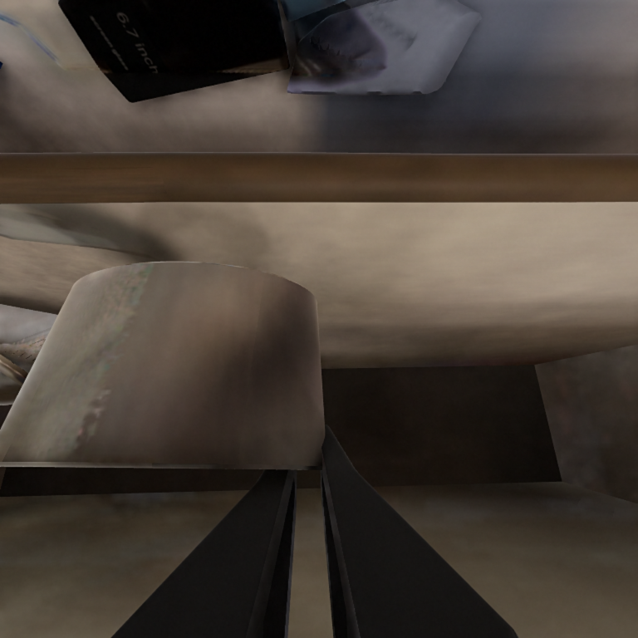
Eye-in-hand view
Query: What's the z-distance of the point at (x=305, y=49) from the camera?
Result: 256 mm
Query: What's the z-distance of the grey-beige tapered cylinder @ (x=124, y=351) from the camera?
Result: 64 mm
Query: What's the z-distance of the point at (x=268, y=492) from the camera?
Result: 70 mm
Query: What's the z-distance of the point at (x=329, y=566) from the camera?
Result: 79 mm
Query: What's the z-distance of the point at (x=143, y=338) from the camera?
Result: 66 mm
Query: What's the z-distance of the point at (x=250, y=472) from the camera?
Result: 562 mm
Query: Estimate the true distance between the point at (x=329, y=566) and the grey-beige tapered cylinder @ (x=124, y=351).
Result: 78 mm
Query: As seen in the photo, which lies farther from the camera: the point at (x=94, y=355) or the point at (x=164, y=69)?
Result: the point at (x=164, y=69)
